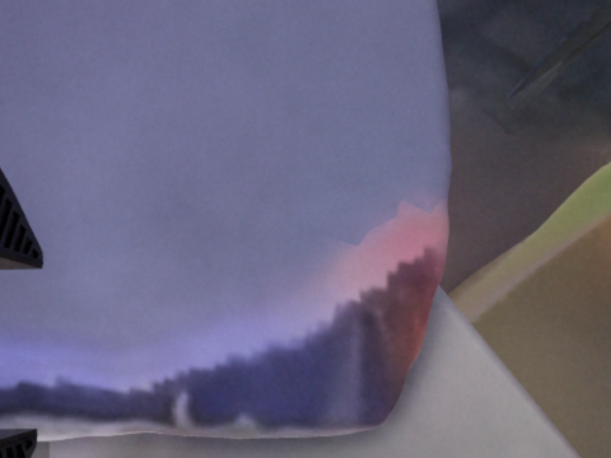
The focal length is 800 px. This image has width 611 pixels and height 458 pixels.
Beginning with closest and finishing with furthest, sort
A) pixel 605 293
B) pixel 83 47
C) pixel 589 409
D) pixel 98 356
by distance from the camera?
1. pixel 98 356
2. pixel 83 47
3. pixel 589 409
4. pixel 605 293

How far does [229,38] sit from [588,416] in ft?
1.283

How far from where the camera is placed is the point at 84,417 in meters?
0.242

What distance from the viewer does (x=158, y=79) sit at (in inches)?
10.80

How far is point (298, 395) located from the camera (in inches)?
9.88

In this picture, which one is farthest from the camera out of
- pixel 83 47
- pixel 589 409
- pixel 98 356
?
pixel 589 409

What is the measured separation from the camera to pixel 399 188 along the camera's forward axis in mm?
280

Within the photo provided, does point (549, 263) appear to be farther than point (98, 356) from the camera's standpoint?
Yes

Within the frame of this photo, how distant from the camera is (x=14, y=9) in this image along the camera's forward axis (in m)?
0.274

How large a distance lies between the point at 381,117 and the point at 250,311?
0.087 meters

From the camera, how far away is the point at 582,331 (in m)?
0.566

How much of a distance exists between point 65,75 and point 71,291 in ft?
0.246

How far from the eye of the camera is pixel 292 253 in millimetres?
263

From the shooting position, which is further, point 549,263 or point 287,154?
point 549,263

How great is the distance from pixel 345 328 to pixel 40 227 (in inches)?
4.05

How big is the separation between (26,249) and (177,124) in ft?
0.291

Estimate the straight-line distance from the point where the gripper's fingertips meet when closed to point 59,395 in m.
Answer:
0.045

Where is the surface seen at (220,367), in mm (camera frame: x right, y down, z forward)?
(-26, 43, 246)

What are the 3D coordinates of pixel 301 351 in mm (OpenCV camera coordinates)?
(-1, 39, 253)

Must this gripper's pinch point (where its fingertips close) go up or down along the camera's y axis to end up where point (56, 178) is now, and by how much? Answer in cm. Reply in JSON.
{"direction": "up", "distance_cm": 4.6}

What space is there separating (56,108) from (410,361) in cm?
14.5

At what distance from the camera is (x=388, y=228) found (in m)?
0.274

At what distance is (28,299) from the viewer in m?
0.247

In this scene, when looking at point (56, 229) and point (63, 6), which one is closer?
point (56, 229)

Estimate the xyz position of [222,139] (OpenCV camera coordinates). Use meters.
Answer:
(-0.028, -0.030, 0.271)

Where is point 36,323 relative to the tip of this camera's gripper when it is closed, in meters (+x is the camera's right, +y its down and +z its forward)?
(-0.003, -0.001, 0.044)
